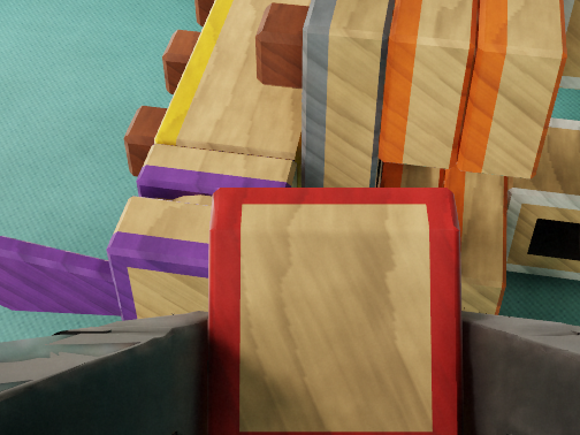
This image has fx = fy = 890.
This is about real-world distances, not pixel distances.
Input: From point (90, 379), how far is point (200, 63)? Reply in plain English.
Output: Roughly 15 cm in a straight line.
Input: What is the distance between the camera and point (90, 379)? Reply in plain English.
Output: It's 7 cm away.
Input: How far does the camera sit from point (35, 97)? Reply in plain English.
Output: 30 cm from the camera.
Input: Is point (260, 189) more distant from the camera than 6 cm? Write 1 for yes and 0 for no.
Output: 1
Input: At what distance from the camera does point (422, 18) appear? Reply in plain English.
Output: That's 16 cm.
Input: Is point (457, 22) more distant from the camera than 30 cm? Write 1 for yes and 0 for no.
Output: 0
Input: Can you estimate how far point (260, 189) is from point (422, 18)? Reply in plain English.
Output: It comes to 7 cm.
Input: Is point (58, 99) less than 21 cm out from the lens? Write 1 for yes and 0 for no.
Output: 0
